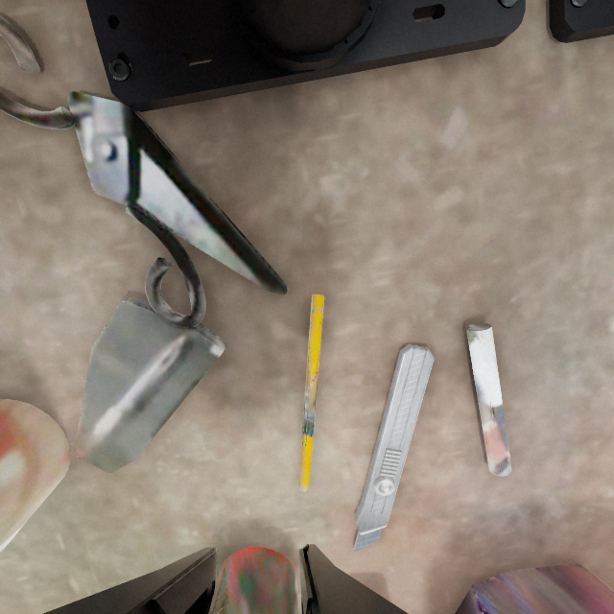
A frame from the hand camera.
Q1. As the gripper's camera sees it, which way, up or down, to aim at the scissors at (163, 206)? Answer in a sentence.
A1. Seen from the hand camera, aiming at the scissors calls for a shift up.

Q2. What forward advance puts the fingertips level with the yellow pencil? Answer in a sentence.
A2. Depth-wise, along the approach, the yellow pencil lies in front of the fingers by 8.1 cm.

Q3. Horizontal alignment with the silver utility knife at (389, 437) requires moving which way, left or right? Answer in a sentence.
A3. The side of the gripper that the silver utility knife at (389, 437) is on is the right.

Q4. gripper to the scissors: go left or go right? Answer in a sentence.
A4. To reach the scissors, the hand has to go left.

